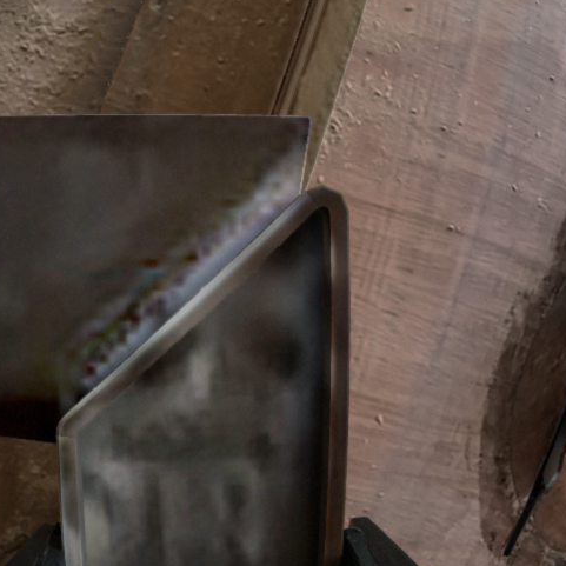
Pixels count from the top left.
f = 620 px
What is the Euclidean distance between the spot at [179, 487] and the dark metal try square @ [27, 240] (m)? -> The distance is about 0.041 metres.
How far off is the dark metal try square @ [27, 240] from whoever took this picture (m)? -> 0.081 metres from the camera.
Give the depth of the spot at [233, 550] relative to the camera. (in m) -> Roughly 0.084 metres from the viewpoint.
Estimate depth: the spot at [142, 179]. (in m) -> The camera is 0.083 metres from the spot at [142, 179].
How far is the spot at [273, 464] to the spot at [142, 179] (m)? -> Approximately 0.043 metres.
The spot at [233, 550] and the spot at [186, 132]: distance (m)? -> Somewhere around 0.060 metres.
